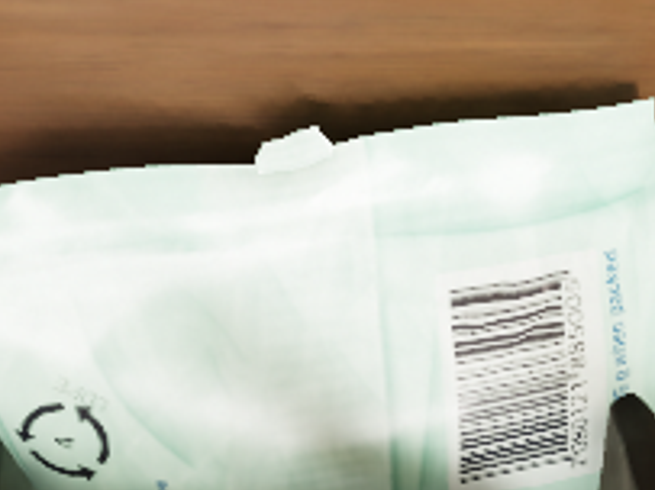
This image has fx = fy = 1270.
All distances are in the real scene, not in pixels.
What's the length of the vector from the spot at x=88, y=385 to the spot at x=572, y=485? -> 52 millimetres.
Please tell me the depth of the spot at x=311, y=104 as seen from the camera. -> 138 millimetres.
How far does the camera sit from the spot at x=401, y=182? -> 125 millimetres.
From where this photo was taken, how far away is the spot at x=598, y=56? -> 130 millimetres.
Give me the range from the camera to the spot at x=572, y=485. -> 135 millimetres.
